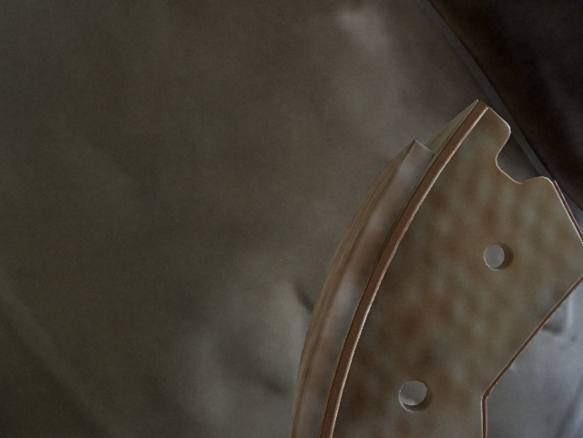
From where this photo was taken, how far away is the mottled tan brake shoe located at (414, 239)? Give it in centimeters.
9.7 cm
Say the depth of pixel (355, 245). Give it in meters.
0.080 m
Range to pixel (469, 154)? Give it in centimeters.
9.7 cm
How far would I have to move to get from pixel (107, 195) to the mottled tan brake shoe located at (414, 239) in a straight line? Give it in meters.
0.073 m
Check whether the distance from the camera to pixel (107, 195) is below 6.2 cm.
nope
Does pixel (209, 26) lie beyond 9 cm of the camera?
yep
